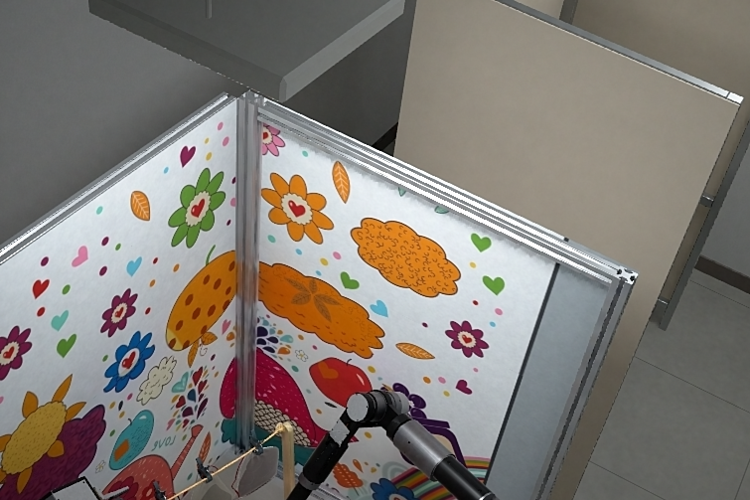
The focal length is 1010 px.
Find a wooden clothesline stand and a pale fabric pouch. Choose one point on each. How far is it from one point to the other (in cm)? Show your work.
Wooden clothesline stand: pixel (289, 470), depth: about 220.5 cm
Pale fabric pouch: pixel (256, 464), depth: about 210.2 cm
Difference across the image: about 5.5 cm
Depth difference = 220.5 - 210.2 = 10.3 cm
Total distance = sqrt(difference across the image^2 + depth difference^2) = sqrt(5.5^2 + 10.3^2) = 11.7 cm
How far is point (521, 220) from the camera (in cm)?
179.8
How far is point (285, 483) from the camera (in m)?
2.26
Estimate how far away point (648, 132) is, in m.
2.37
